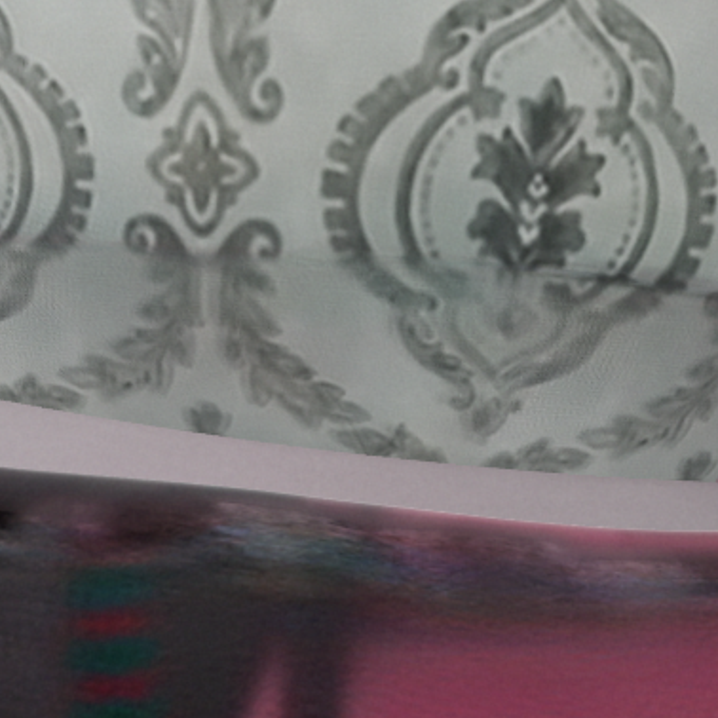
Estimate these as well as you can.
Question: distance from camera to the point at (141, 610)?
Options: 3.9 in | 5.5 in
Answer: 5.5 in

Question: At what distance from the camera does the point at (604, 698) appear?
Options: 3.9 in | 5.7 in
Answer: 5.7 in

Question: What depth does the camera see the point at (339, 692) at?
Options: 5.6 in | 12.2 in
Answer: 5.6 in

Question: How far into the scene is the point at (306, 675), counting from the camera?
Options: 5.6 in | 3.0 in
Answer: 5.6 in

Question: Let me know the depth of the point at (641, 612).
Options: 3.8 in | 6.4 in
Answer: 6.4 in

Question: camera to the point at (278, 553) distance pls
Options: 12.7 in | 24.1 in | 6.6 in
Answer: 6.6 in

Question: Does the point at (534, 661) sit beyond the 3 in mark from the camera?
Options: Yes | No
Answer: Yes

